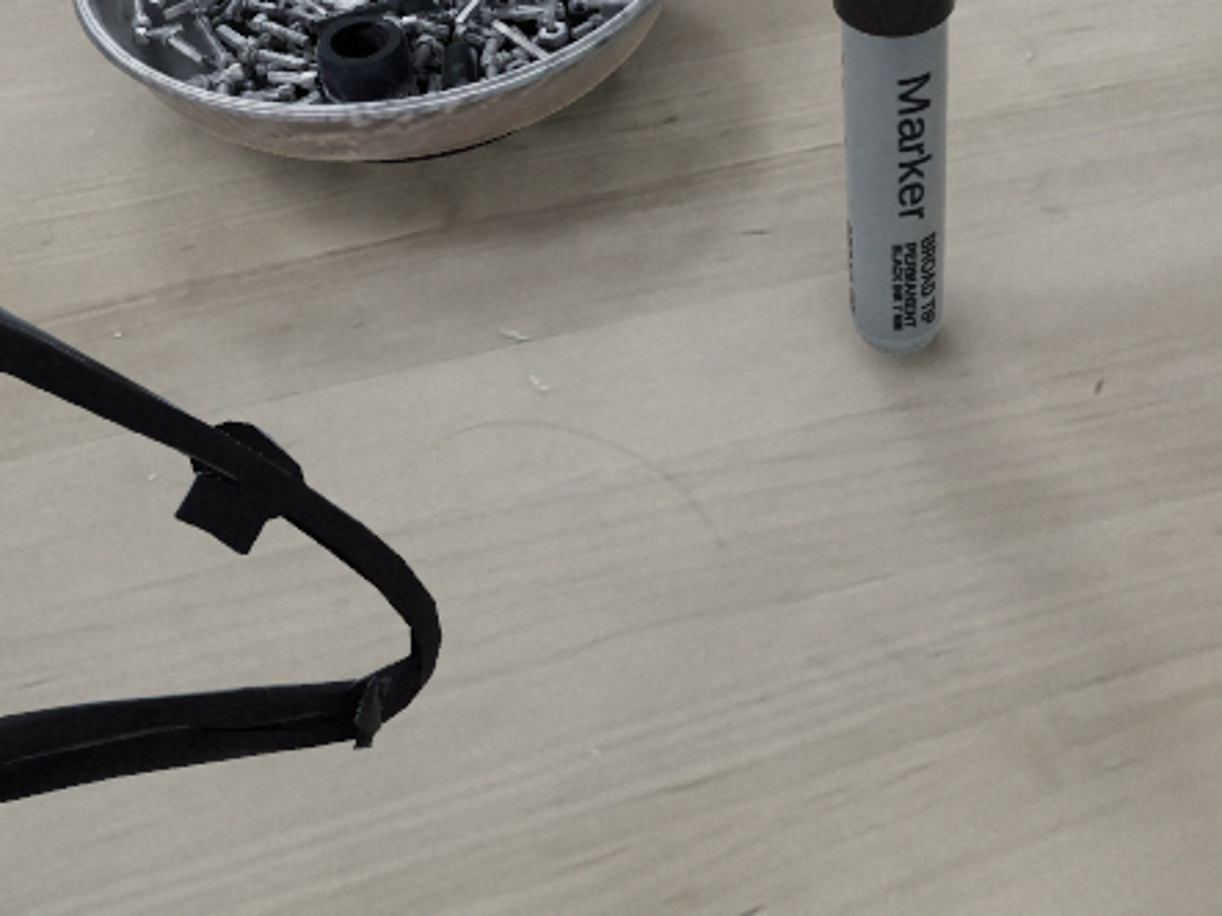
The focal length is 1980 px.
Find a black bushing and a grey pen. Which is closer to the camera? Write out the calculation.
Black bushing: at (371, 45), depth ≈ 46.2 cm
Grey pen: at (892, 310), depth ≈ 41.6 cm
Depths: 41.6 < 46.2
Answer: grey pen
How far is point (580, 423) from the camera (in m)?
0.417
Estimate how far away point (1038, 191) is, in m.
0.468
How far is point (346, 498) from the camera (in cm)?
40.3
